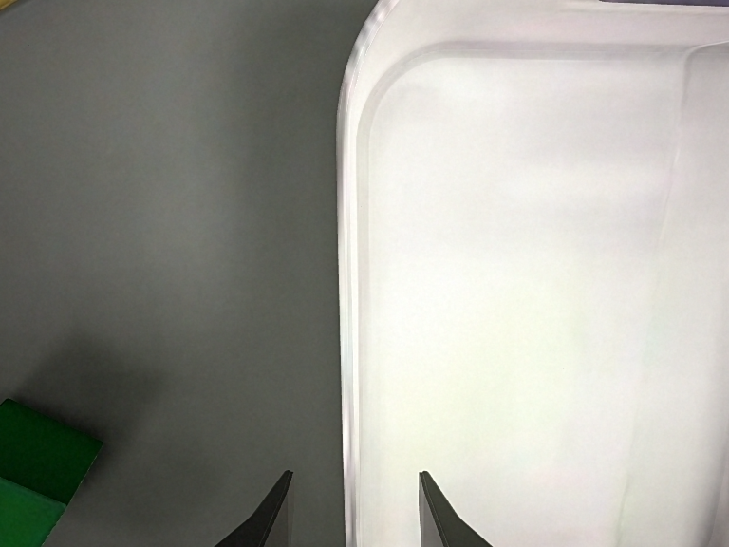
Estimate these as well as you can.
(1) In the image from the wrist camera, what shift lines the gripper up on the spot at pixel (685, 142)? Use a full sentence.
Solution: Getting the TCP in line with the spot at pixel (685, 142) takes 13.1 centimetres right and 11.6 centimetres up.
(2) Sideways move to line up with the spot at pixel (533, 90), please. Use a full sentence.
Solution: The arm's lateral step to align the jaws with the spot at pixel (533, 90) is 6.6 centimetres right.
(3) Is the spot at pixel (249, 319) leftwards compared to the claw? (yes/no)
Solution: yes
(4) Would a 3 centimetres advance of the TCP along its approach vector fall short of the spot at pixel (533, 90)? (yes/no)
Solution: yes
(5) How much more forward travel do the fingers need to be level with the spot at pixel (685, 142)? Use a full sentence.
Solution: The remaining forward travel before the fingers are even with the spot at pixel (685, 142) is 5.5 centimetres.
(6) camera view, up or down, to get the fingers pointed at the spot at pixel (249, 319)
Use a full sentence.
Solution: For the jaws to point directly at the spot at pixel (249, 319), the camera frame direction is up.
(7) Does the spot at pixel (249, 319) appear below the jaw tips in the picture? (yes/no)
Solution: No.
